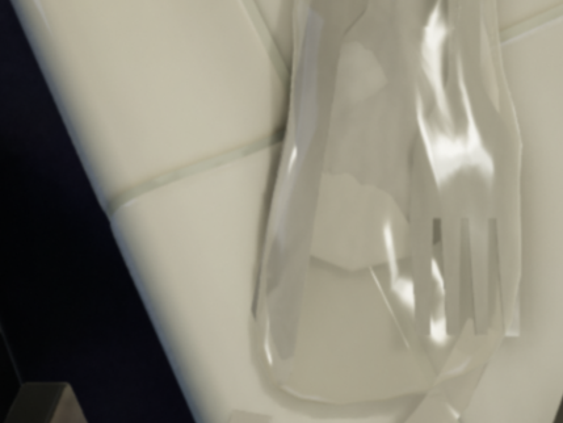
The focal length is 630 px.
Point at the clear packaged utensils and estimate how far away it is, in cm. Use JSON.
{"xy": [381, 197], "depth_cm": 13.5}
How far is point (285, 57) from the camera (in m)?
0.155
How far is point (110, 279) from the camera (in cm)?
47.5
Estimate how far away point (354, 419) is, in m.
0.144
